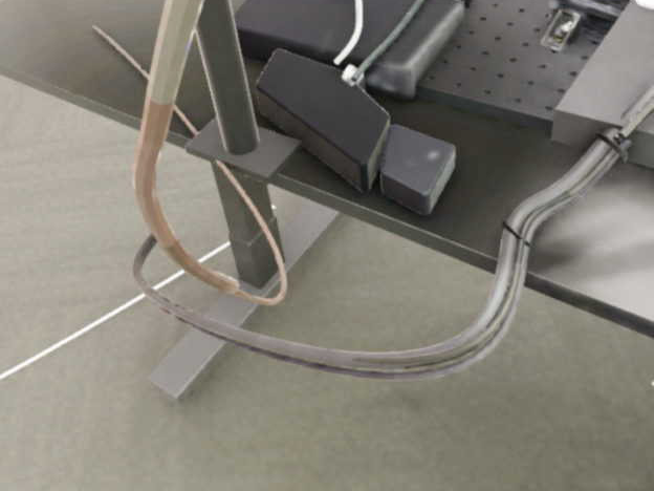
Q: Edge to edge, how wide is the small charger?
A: 50 mm
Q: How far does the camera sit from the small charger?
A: 540 mm
